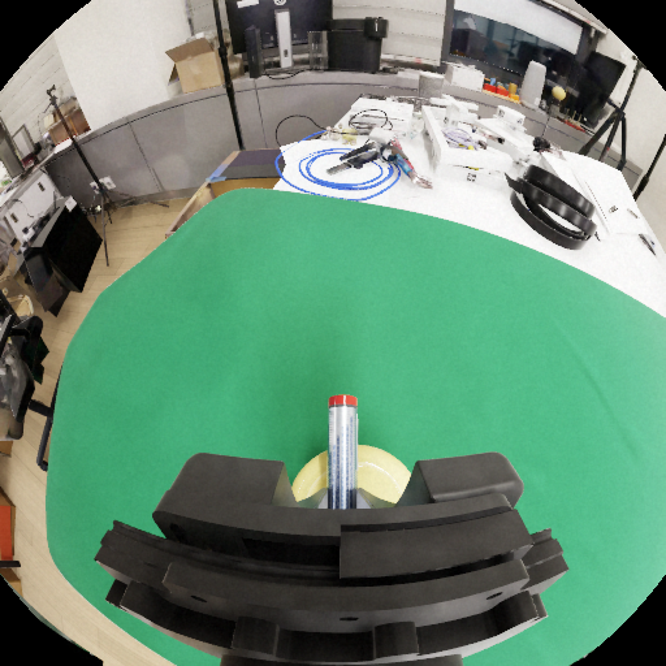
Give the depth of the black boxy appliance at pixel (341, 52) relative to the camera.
33.6 in.
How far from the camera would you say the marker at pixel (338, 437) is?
5.7 in.
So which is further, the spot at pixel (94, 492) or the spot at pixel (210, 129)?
The spot at pixel (210, 129).
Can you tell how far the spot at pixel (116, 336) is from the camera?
12.0 in.
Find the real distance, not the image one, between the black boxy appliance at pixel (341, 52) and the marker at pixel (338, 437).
60.3 in.
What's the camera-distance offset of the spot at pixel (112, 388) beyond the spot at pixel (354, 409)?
4.6 in.
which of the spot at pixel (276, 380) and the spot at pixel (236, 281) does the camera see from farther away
The spot at pixel (236, 281).
